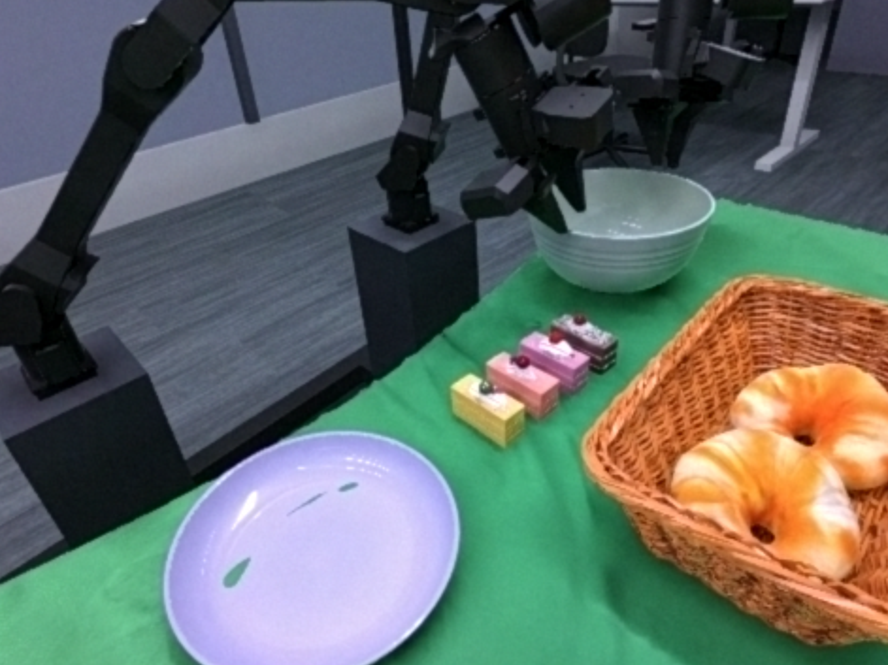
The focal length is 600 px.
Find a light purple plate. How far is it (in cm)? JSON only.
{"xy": [376, 564], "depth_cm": 41.5}
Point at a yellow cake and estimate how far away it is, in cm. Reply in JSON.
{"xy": [487, 419], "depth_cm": 50.2}
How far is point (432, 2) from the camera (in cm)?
47.3
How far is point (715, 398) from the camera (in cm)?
48.7
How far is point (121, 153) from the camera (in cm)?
52.0
